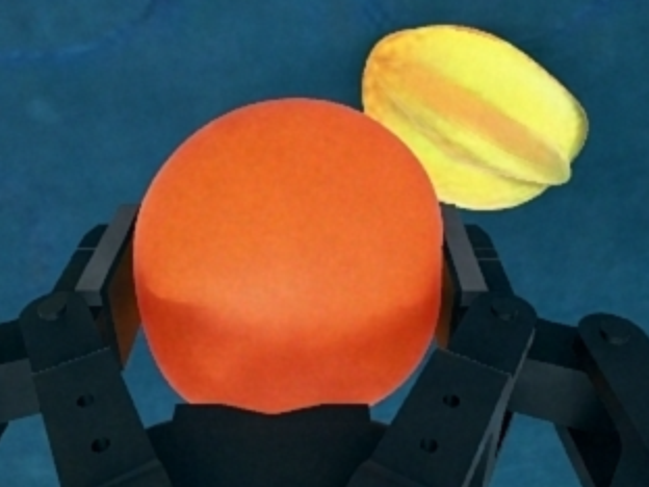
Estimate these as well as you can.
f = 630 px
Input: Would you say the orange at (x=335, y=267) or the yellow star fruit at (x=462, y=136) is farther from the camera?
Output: The yellow star fruit.
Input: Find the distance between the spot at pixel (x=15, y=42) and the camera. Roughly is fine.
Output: 27 cm.
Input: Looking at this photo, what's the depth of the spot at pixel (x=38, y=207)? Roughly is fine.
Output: 31 cm.
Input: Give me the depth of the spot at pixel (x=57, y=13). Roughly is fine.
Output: 26 cm.
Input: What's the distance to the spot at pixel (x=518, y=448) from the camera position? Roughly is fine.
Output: 42 cm.
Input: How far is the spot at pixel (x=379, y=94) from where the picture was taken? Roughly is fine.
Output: 24 cm.
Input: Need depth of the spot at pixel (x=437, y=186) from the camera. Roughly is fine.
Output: 26 cm.
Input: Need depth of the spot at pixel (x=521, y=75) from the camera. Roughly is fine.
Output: 23 cm.
